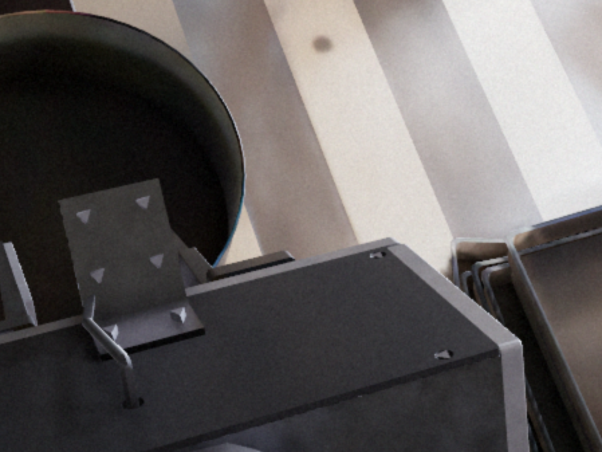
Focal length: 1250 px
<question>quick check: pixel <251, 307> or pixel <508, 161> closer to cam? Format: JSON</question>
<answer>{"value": "pixel <251, 307>"}</answer>
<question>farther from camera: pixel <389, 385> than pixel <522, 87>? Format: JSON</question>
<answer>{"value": false}</answer>
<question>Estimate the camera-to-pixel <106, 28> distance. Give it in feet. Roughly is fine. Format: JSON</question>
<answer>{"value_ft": 2}</answer>
